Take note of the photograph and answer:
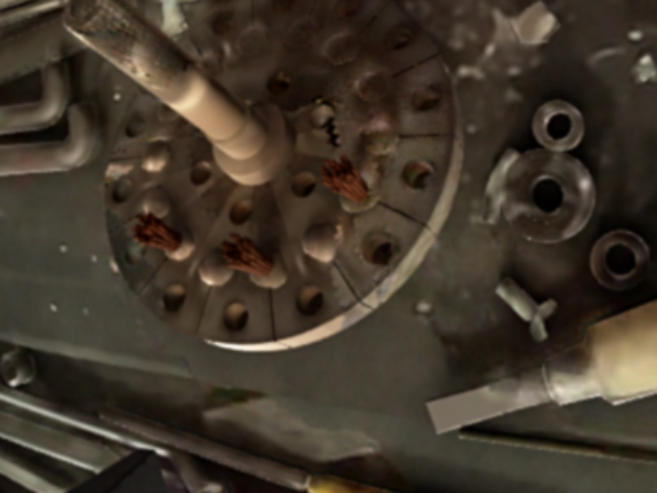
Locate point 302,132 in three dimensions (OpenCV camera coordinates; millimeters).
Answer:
(-9, -38, 239)

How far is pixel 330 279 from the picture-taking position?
22.1cm

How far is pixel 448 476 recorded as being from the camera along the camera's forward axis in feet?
0.863

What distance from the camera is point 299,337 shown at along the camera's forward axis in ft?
0.729

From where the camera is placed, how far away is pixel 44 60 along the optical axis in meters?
0.330

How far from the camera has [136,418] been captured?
32.1 cm

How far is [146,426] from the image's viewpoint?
1.039ft

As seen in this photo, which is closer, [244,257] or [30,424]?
[244,257]

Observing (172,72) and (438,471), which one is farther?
(438,471)

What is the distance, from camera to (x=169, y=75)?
18.9 centimetres

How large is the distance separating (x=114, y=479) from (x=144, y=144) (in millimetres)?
185

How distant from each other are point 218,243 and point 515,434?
12.3 centimetres

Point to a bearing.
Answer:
(526, 172)

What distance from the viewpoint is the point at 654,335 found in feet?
0.651

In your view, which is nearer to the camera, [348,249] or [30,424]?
[348,249]

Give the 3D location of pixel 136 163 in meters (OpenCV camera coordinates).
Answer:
(-0.071, -0.031, 0.265)

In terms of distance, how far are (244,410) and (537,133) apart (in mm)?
165

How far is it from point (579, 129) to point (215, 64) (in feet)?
0.428
